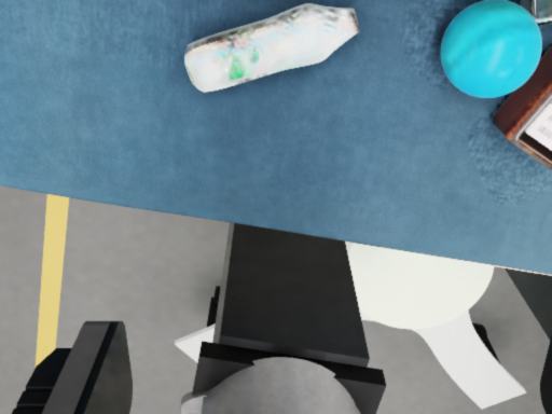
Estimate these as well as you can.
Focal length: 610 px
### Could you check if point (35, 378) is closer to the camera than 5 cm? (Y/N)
N

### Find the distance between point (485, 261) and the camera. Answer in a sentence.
The camera is 51.2 cm from point (485, 261).

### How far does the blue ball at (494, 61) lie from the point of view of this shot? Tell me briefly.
Estimated at 37.4 cm.

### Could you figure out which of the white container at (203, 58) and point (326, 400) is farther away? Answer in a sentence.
I'd go with point (326, 400).

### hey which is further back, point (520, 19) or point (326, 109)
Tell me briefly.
Point (326, 109), by depth.

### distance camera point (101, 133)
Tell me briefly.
Estimated at 46.0 cm.

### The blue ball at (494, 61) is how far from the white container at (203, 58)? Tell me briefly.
About 18.7 cm, straight-line.

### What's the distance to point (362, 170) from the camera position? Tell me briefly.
47.5 cm.

